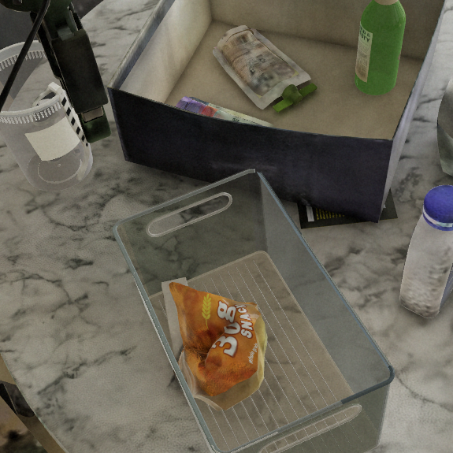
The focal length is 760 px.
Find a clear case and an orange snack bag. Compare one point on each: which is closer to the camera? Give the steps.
Clear case: pixel (254, 449), depth ≈ 57.1 cm
Orange snack bag: pixel (211, 344), depth ≈ 70.0 cm
Depths: 57.1 < 70.0
Answer: clear case
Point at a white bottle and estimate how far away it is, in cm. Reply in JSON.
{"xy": [429, 284], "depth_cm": 69.0}
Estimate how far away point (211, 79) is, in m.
0.968
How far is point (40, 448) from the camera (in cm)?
112.6
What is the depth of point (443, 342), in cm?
72.4
